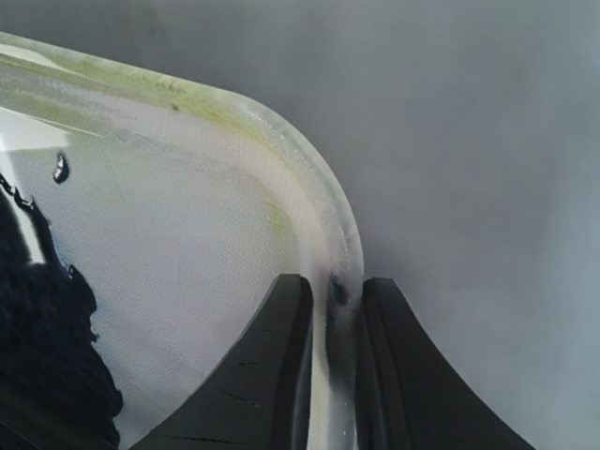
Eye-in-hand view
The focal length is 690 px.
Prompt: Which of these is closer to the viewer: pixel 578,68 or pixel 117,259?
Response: pixel 578,68

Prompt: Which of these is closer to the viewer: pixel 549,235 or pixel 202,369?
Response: pixel 549,235

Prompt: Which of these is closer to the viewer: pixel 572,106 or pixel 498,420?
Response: pixel 498,420

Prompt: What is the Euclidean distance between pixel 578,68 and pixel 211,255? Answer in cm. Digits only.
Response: 7.9

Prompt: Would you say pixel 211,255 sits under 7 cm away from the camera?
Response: No.

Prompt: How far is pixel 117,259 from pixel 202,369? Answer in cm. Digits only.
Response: 3.3

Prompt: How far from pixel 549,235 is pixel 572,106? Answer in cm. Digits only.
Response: 2.8

